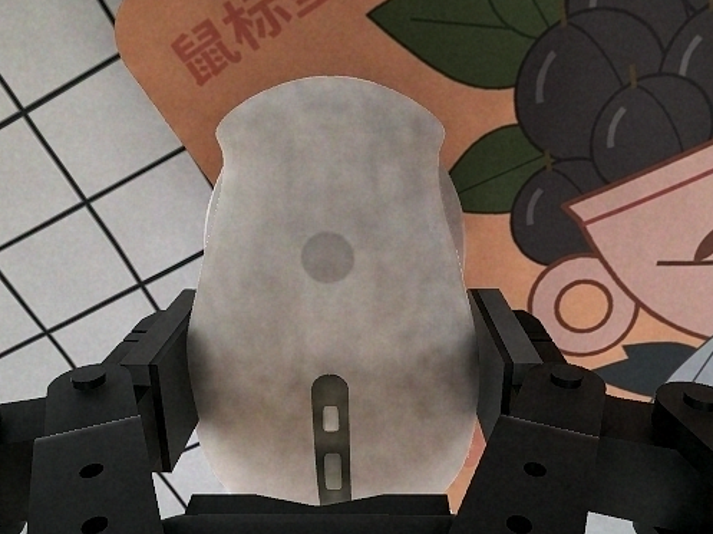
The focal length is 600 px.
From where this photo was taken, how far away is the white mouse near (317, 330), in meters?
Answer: 0.11 meters.
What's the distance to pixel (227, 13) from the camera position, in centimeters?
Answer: 15 centimeters.
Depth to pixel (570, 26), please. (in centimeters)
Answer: 15 centimeters.
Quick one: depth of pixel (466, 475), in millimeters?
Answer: 203 millimeters.
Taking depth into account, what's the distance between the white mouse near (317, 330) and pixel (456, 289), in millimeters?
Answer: 27 millimeters.
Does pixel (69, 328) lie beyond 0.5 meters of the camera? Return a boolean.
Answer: False
